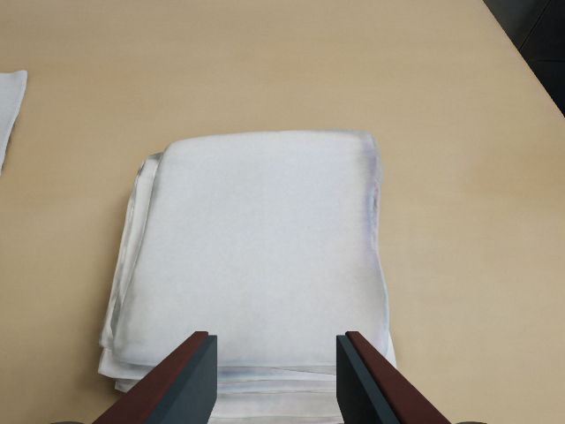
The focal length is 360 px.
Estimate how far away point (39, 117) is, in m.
0.354
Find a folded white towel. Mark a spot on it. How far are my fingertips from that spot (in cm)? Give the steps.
Where the fingertips would meet: pixel (276, 366), depth ≈ 11.1 cm
Folded white towel: pixel (254, 279), depth ≈ 21.1 cm
Forward = object depth - fingertip depth = 21.1 - 11.1 = 10.0 cm
Right of the fingertips ≈ -1.4 cm
Down from the fingertips ≈ -0.8 cm
Distance = sqrt(forward^2 + right^2 + down^2) = sqrt(10.0^2 + (-1.4)^2 + (-0.8)^2) = 10.1 cm
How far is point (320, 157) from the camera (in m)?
0.263
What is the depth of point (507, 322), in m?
0.266
